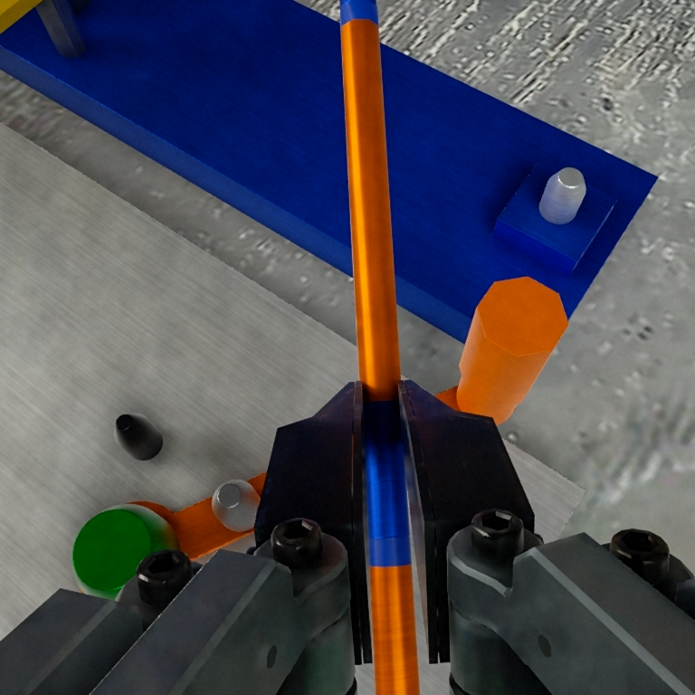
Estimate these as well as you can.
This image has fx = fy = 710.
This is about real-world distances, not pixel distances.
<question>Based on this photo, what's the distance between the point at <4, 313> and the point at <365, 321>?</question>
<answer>7.0 inches</answer>
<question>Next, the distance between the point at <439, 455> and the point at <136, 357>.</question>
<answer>7.1 inches</answer>
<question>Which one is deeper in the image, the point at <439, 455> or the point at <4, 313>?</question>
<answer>The point at <4, 313></answer>
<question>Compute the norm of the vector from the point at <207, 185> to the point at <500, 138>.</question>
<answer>4.8 inches</answer>
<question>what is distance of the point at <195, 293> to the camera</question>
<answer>10.3 inches</answer>
